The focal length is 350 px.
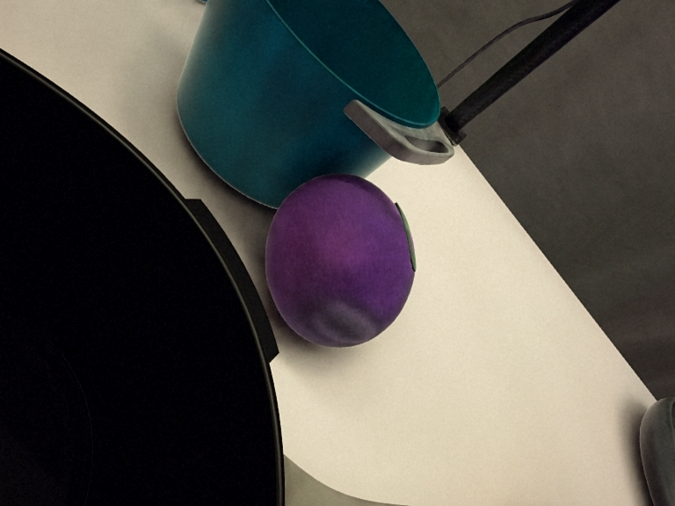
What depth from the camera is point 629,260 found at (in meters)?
0.81

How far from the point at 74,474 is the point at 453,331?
207 mm

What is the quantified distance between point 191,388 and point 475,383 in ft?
0.67

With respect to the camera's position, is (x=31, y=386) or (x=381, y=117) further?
(x=381, y=117)

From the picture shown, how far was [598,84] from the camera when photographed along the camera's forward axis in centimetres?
66.8

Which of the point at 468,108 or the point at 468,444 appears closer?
the point at 468,444

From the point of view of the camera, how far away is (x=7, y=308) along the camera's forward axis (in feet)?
0.31

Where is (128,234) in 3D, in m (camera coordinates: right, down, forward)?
(-0.038, -0.003, 0.064)

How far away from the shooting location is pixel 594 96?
67.7 cm

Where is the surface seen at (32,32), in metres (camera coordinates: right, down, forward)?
(-0.129, -0.093, 0.147)

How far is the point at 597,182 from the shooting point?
2.439 feet

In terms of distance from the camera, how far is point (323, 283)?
5.07 inches

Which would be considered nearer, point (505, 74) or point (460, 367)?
point (460, 367)

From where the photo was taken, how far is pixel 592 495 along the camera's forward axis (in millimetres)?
249

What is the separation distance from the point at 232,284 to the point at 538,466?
0.859 ft

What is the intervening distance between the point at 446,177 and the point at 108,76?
28.8 centimetres

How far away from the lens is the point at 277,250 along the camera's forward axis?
0.14 meters

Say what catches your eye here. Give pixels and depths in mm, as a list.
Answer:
- purple plush (325,275): 128 mm
